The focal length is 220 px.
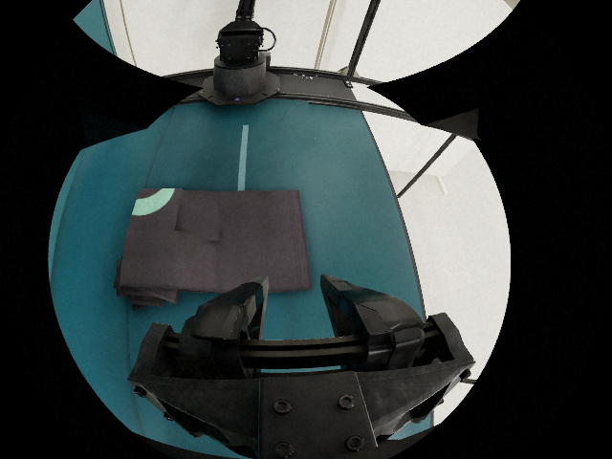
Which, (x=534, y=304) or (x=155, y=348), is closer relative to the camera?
(x=534, y=304)

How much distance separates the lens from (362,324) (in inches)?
3.31

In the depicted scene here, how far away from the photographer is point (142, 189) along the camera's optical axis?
28.5 centimetres

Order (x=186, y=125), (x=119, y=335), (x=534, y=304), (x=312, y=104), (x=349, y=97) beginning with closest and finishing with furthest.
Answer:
(x=534, y=304)
(x=119, y=335)
(x=186, y=125)
(x=312, y=104)
(x=349, y=97)

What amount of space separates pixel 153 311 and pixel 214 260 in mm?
128

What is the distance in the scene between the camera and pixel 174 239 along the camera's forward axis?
0.266 m

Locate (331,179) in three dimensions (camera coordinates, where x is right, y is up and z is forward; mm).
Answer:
(47, 93, 391)

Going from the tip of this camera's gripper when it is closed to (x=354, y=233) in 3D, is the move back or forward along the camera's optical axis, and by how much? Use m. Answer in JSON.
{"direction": "forward", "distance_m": 0.189}

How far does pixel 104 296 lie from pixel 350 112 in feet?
2.170

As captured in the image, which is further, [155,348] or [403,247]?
[403,247]

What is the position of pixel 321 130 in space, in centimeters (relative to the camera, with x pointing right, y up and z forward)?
(3.5, 21.9, 44.3)

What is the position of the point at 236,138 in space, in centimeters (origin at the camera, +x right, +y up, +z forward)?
(-14.0, 18.5, 39.6)

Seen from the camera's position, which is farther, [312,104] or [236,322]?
[312,104]

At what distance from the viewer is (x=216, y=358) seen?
7.2 centimetres

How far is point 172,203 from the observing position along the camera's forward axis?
29.2cm

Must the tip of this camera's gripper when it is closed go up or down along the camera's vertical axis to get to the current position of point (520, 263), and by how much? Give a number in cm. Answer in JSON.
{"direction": "up", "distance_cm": 3.6}

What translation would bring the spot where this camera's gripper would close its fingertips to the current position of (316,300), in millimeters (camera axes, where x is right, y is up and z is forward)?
(23, -63, 135)

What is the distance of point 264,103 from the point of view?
44.8cm

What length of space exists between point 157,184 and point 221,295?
13.38 inches

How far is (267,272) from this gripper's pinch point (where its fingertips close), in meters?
0.140

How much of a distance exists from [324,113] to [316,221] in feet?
0.978

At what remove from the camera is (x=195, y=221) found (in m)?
0.296

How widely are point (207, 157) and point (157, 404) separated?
15.57 inches

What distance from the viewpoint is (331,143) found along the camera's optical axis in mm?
430

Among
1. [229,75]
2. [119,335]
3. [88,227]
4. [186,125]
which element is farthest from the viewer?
[186,125]

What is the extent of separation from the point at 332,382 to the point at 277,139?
432mm

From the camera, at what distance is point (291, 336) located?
27.3 centimetres
